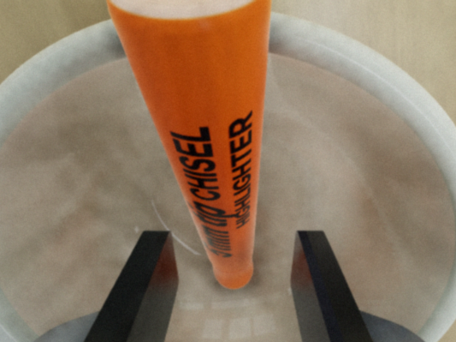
side shift to align with the point at (316, 191)	1.4 inches right
three-part gripper move to the point at (87, 16)	2.1 inches left, 2.7 inches up, 1.9 inches forward
distance, fingertips to the point at (194, 300)	2.3 inches
remaining stroke from fingertips to the point at (316, 191)	1.4 inches
